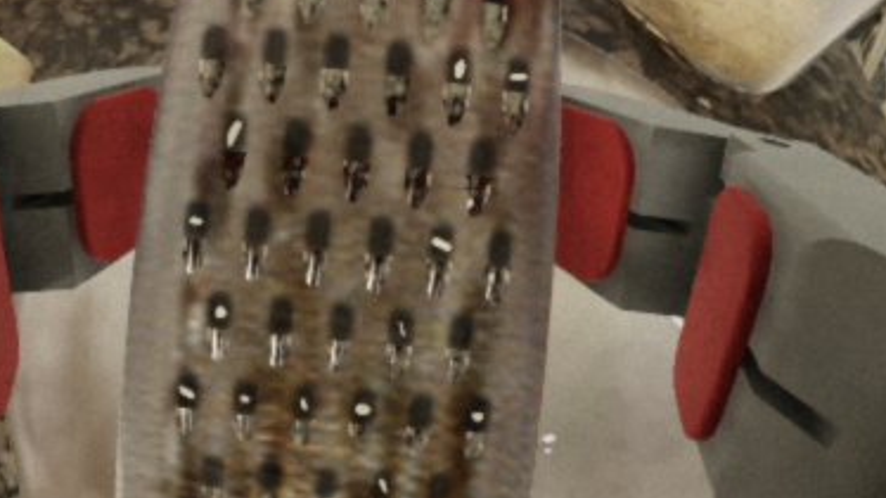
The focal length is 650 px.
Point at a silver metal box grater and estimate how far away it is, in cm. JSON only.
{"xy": [432, 67], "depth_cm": 10.6}
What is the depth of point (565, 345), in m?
0.260
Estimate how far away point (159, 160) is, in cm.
10.5
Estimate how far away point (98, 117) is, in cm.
10.5
